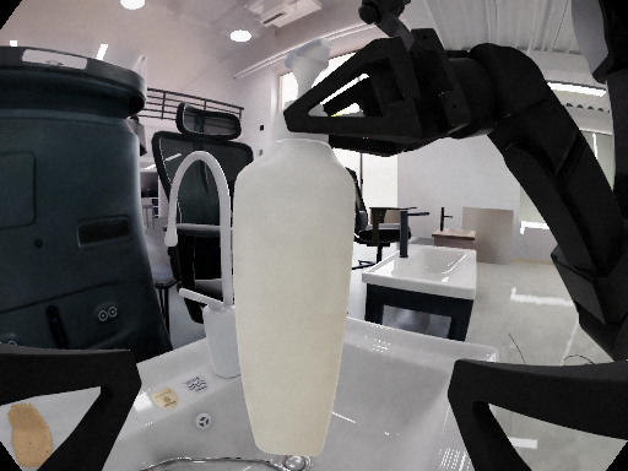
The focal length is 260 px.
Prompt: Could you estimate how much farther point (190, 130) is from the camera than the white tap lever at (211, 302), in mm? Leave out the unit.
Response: 607

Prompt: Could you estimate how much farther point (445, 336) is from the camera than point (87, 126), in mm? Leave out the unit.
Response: 685

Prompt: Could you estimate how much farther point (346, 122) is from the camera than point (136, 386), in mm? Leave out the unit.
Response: 79

